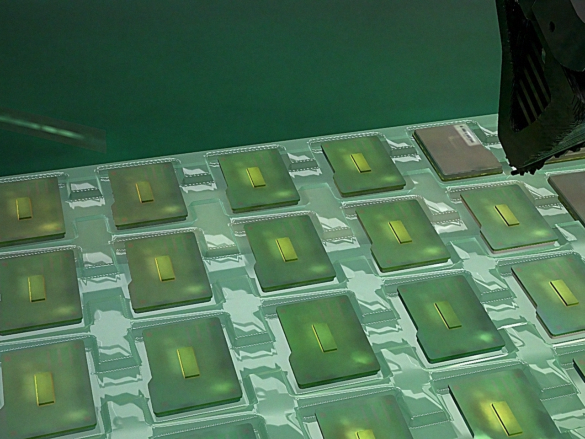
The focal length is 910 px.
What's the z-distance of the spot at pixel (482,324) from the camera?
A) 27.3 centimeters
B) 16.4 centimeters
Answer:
A)
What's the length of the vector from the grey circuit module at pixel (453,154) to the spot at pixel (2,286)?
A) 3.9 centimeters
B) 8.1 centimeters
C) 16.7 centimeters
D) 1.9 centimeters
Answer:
C)
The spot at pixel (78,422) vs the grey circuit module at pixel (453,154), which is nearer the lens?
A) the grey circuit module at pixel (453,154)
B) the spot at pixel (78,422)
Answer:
B)
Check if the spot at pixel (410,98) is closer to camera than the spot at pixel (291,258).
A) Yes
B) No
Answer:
B)
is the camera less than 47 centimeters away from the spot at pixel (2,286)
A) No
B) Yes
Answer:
B)
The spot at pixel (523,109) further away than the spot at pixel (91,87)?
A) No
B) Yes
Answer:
A)
